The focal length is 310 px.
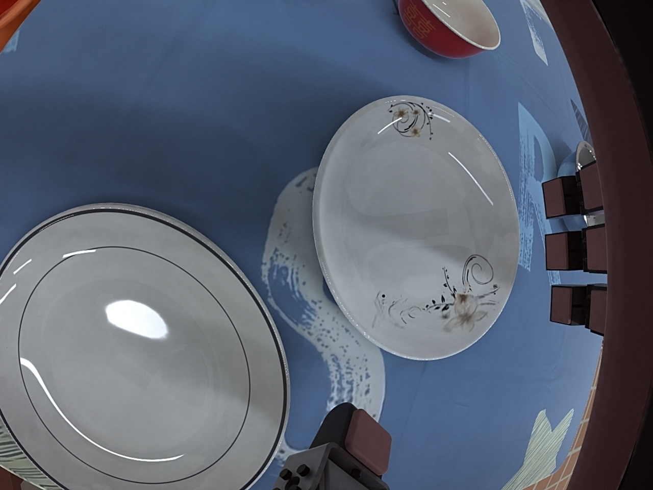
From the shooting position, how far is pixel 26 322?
101mm

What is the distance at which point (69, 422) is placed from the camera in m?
0.11

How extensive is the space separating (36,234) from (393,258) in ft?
0.67

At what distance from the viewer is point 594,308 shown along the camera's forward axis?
126 mm

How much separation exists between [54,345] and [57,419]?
0.04m

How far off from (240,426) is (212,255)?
0.09 metres

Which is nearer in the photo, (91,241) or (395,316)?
(91,241)

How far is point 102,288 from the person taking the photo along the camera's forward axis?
0.410ft

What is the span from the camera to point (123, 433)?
4.72 inches

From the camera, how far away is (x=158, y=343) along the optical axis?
134 millimetres

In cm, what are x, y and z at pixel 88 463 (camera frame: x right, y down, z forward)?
(-13.4, 12.2, 10.2)

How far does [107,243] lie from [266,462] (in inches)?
5.27

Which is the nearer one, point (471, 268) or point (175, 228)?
point (175, 228)

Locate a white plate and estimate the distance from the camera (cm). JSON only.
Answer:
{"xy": [448, 225], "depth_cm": 21.5}

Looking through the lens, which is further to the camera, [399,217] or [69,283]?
[399,217]

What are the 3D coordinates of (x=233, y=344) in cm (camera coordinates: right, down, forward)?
(-4.7, 5.0, 14.3)

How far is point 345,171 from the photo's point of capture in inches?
7.04

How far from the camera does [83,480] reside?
3.70 inches
